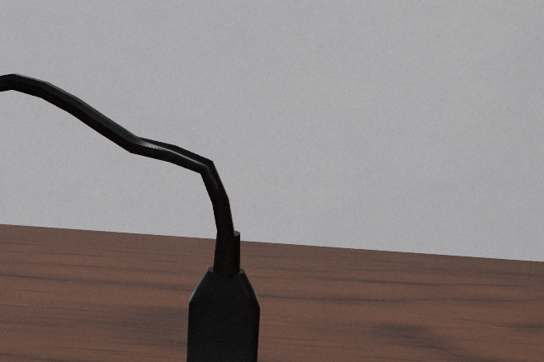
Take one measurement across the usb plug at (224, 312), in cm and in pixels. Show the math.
Actual span ~ 1.6 cm
Endpoints: (188, 310), (259, 314)
Span in the image = sqrt((259 - 188)**2 + (314 - 310)**2) = 71 px
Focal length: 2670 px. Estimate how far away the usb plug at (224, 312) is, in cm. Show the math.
Distance = focal length * actual span / span in the image = 2670 * 1.6 / 71 = 60.2 cm
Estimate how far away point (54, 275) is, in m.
0.84
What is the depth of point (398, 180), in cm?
86.8
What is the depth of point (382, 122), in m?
0.86
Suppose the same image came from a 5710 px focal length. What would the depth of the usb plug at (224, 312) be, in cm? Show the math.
Distance = focal length * actual span / span in the image = 5710 * 1.6 / 71 = 128.7 cm
